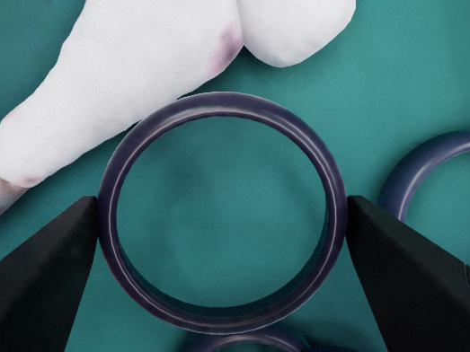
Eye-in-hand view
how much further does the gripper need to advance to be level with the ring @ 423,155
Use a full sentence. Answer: Along the gripper's pointing direction, the ring @ 423,155 lies ahead of the fingertips by 4.1 centimetres.
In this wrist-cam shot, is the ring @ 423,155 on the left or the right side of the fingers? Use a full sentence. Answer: With the gripper as reference, the ring @ 423,155 sits to the right.
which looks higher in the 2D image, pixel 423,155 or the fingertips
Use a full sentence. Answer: Pixel 423,155 is higher in the 2D image.
